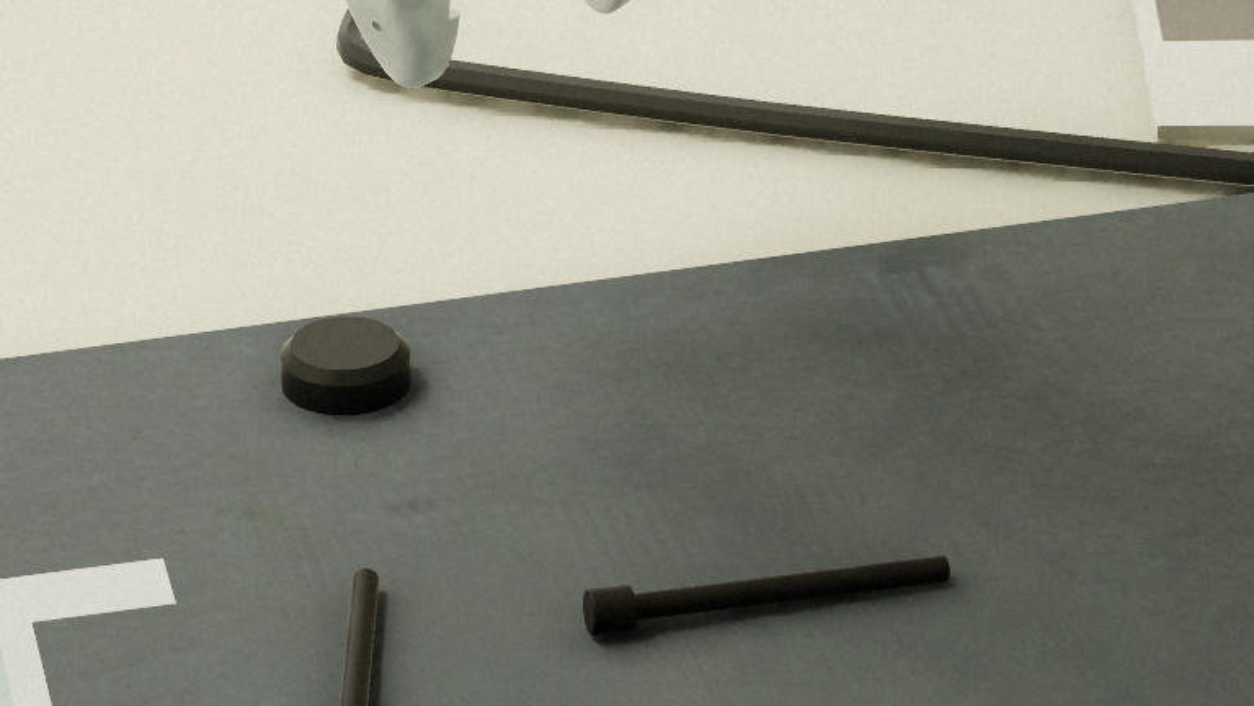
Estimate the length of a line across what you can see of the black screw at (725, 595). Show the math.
True span: about 4.2 cm
Endpoints: (583, 613), (950, 567)
Span in pixels = sqrt((950 - 583)^2 + (613 - 567)^2) = 370 px
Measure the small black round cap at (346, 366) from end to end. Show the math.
True span: about 1.5 cm
Endpoints: (280, 366), (411, 366)
Span in pixels = 411 - 280 = 131 px
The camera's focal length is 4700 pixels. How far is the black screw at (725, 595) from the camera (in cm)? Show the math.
Distance = focal length * true span / span in pixels = 4700 * 4.2 / 370 = 53.4 cm
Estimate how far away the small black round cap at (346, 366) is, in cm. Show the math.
Distance = focal length * true span / span in pixels = 4700 * 1.5 / 131 = 53.8 cm
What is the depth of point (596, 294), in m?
0.583
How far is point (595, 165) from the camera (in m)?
0.621
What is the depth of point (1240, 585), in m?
0.524
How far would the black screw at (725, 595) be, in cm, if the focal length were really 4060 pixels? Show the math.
Distance = focal length * true span / span in pixels = 4060 * 4.2 / 370 = 46.1 cm
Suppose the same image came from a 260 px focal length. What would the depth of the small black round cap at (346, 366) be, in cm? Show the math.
Distance = focal length * true span / span in pixels = 260 * 1.5 / 131 = 3.0 cm
